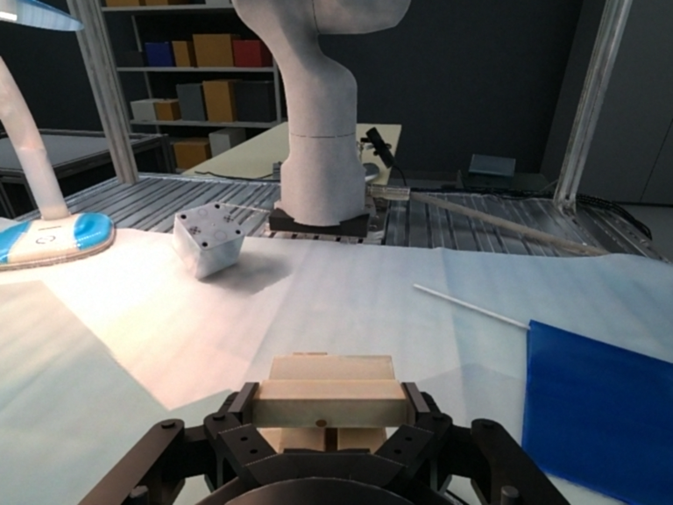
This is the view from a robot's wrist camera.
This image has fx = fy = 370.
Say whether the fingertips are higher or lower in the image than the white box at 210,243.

The fingertips are lower in the image.

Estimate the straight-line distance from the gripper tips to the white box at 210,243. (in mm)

357 millimeters away.

